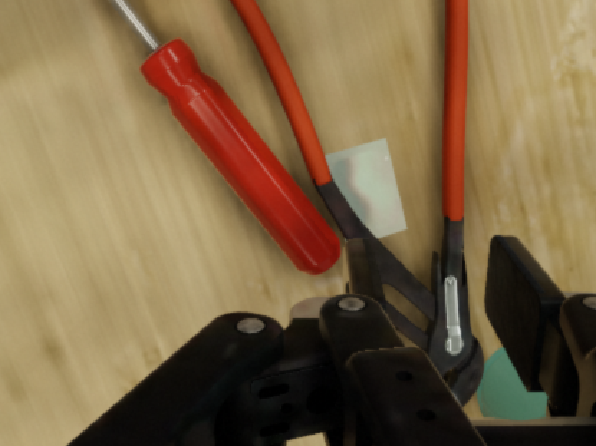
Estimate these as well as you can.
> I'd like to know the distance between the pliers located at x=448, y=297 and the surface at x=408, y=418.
A straight line from the pliers located at x=448, y=297 to the surface at x=408, y=418 would be 25.8 cm long.
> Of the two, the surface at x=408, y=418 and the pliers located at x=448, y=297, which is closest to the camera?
Of the surface at x=408, y=418 and the pliers located at x=448, y=297, nearest the camera position is the surface at x=408, y=418.
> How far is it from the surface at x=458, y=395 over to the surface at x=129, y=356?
The real-world distance between the surface at x=458, y=395 and the surface at x=129, y=356 is approximately 17.0 cm.
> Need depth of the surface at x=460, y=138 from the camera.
From where the picture was taken, the surface at x=460, y=138 is about 31.7 cm away.
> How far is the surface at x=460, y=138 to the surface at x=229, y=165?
The real-world distance between the surface at x=460, y=138 and the surface at x=229, y=165 is approximately 11.1 cm.
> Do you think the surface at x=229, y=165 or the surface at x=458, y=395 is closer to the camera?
Of the surface at x=229, y=165 and the surface at x=458, y=395, the lower depth value goes to the surface at x=229, y=165.
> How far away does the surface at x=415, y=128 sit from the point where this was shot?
The z-distance from the camera to the surface at x=415, y=128 is 32.7 cm.
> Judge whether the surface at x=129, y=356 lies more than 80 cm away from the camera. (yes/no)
no
